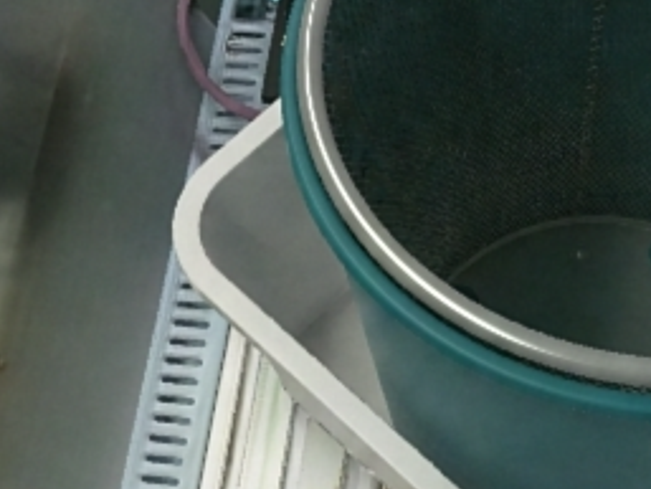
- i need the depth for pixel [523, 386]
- Estimated at 43.2 centimeters.
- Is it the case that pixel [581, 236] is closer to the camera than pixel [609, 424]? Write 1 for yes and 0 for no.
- 0
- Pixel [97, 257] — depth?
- The depth is 80.7 centimeters.
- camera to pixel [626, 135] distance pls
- Around 69.5 centimeters.
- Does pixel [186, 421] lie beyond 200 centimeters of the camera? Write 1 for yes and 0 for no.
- 0
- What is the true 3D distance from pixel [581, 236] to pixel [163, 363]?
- Roughly 22.1 centimeters.
